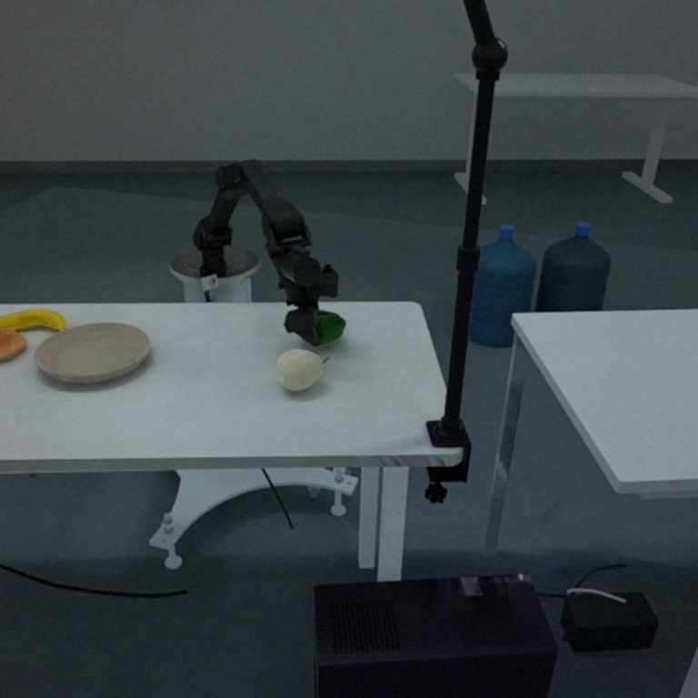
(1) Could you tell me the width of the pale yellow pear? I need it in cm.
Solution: Close to 8cm.
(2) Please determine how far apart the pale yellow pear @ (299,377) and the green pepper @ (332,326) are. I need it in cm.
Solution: It comes to 19cm.
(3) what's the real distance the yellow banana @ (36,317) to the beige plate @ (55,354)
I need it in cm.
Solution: About 14cm apart.
